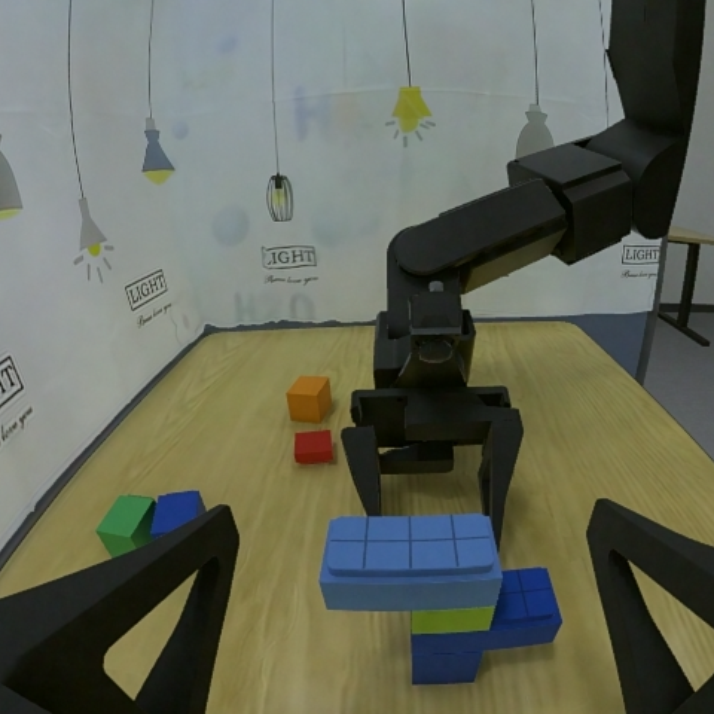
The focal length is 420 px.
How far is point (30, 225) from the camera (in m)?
0.28
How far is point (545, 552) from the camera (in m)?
0.25
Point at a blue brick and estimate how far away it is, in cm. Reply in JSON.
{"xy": [457, 673], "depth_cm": 16.2}
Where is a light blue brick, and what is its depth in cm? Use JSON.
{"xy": [461, 551], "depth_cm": 13.7}
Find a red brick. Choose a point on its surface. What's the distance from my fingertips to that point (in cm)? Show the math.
Where the fingertips would meet: at (414, 528), depth ≈ 10.5 cm
Red brick: at (319, 448), depth ≈ 34.1 cm
Forward = object depth - fingertip depth = 34.1 - 10.5 = 23.6 cm
Right of the fingertips ≈ -6.9 cm
Down from the fingertips ≈ 3.1 cm
Distance = √(forward² + right² + down²) = √(23.6² + (-6.9)² + 3.1²) = 24.8 cm
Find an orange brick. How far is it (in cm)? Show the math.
Position in the image: (307, 405)
Edges: (307, 422), (310, 376)
Span in the image = √((310 - 307)² + (422 - 376)²) = 46 px
Physical span ≈ 4.7 cm
Distance = focal length × physical span / span in the image = 420 × 4.7 / 46 = 42.9 cm
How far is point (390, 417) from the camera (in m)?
0.28
